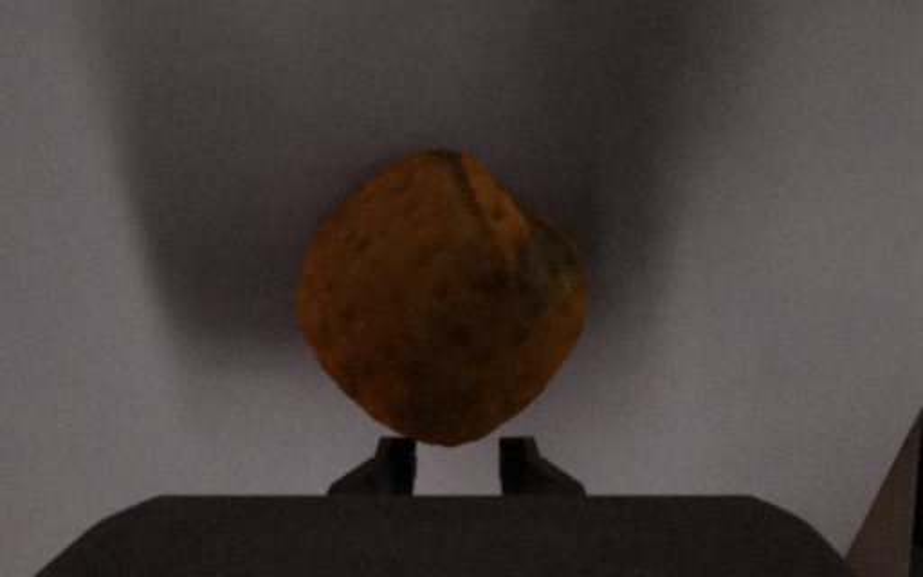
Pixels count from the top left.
Operator: Measure the sideways offset of the spot at pixel (80, 307) from the jaws. [centimetres] Just the number. Use signs: + is right.
Robot: -19.6
Operator: how far left or right do the fingers have to go to be in line with the spot at pixel (781, 408)
[centimetres] Just the number. Use signs: + is right.
Robot: +17.6
Operator: How far is the spot at pixel (83, 276) displaced sideways from the gripper fingers? [centimetres] Just the number. Use signs: + is right.
Robot: -19.1
Operator: Estimate the camera's range to the spot at pixel (80, 307). [centimetres] Just the number.
Robot: 21.5
Operator: If the gripper moves 7 cm in the direction it points, is it still short of the spot at pixel (781, 408), or not? (yes/no)
Robot: no
